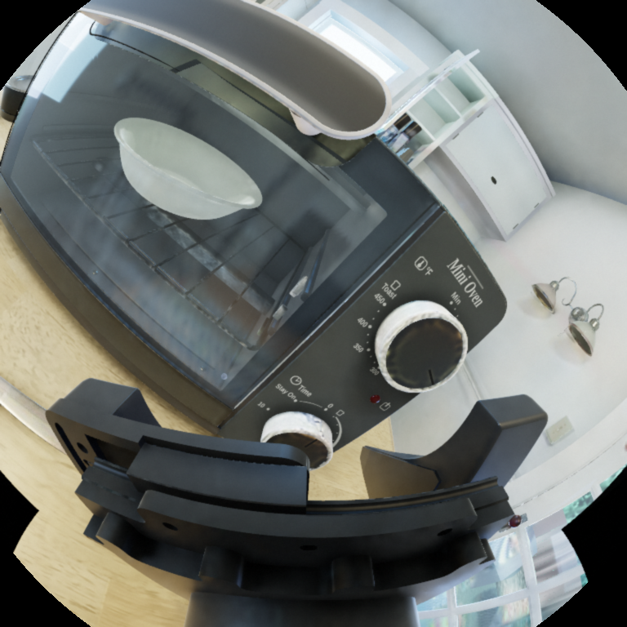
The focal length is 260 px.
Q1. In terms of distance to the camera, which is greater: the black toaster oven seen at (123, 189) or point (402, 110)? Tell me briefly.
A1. Point (402, 110) is the more distant one.

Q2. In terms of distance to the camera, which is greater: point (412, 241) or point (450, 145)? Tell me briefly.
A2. Point (450, 145) is the more distant one.

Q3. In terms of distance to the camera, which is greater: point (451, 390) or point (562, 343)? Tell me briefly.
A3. Point (451, 390) is the more distant one.

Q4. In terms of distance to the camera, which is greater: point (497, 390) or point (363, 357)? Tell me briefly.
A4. Point (497, 390) is the more distant one.

